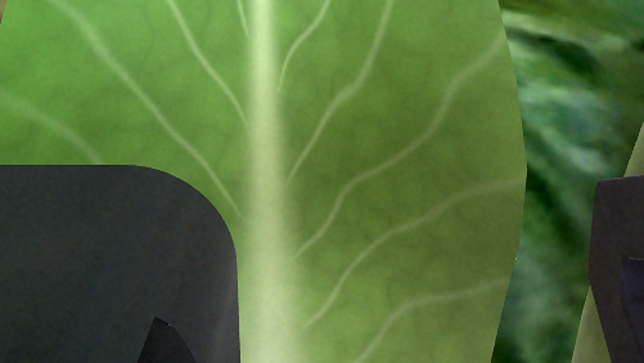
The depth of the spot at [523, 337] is 19.4 cm.
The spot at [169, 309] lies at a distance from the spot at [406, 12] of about 10.5 cm.
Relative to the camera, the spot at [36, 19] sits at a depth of 13.6 cm.
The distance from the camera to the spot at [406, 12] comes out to 14.1 cm.
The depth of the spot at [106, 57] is 14.3 cm.
